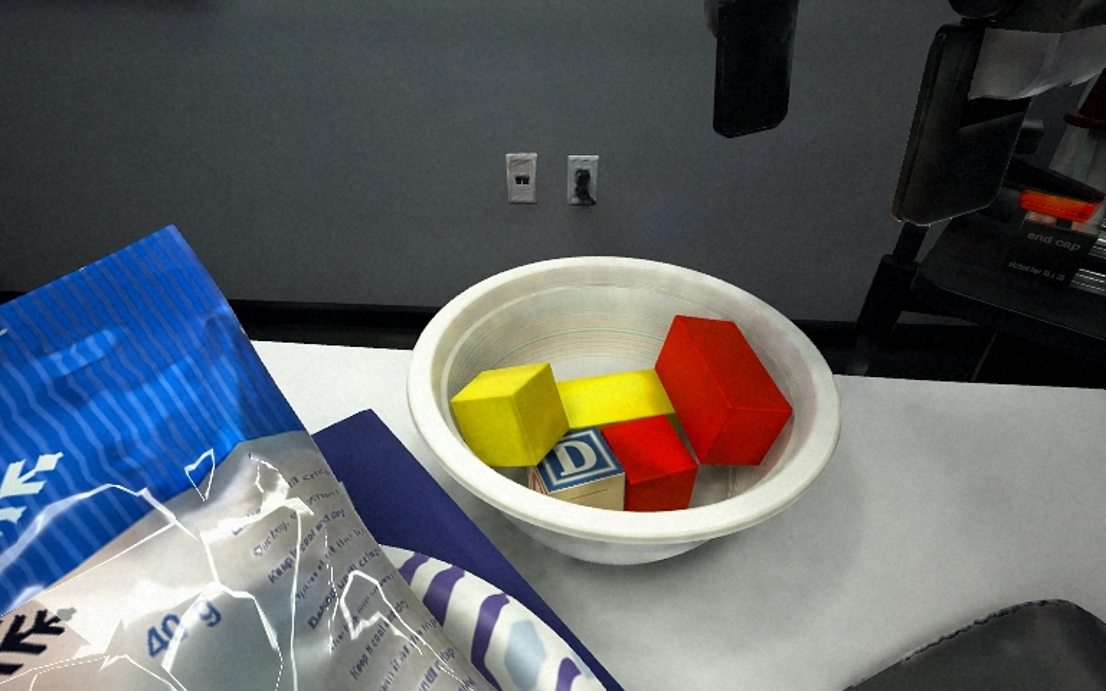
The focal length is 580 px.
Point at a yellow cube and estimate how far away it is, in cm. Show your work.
Location: (494, 412)
Opposite edges: (462, 433), (561, 402)
Span in pixels = sqrt((561 - 462)**2 + (433 - 402)**2) = 104 px
Actual span ~ 3.9 cm
Depth = focal length * actual span / span in pixels = 580 * 3.9 / 104 = 21.8 cm
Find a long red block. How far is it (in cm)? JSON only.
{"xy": [722, 431], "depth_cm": 20.6}
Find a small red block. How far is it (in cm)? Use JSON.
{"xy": [658, 471], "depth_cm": 21.4}
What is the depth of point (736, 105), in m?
0.173
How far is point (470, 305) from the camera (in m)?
0.247
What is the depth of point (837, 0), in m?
1.128
